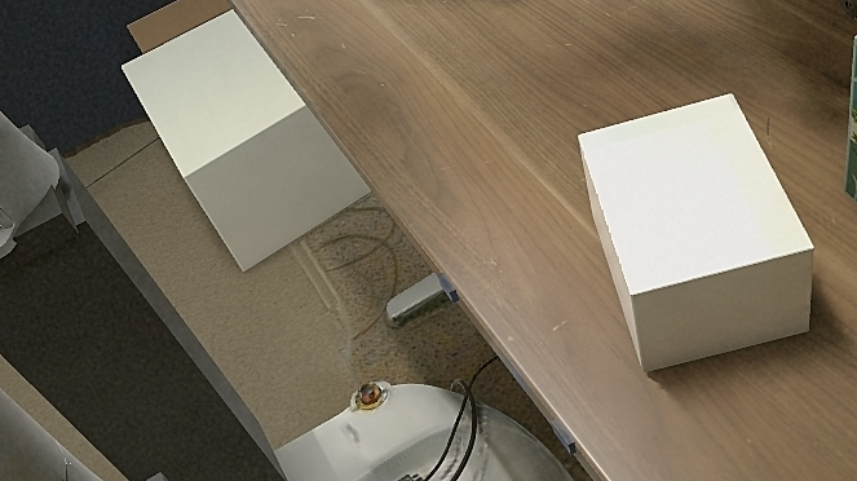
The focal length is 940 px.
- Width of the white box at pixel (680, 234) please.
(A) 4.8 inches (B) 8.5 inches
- A
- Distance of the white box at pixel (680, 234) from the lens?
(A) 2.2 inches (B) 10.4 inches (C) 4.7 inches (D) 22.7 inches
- D
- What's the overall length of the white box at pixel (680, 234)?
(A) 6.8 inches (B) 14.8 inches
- A
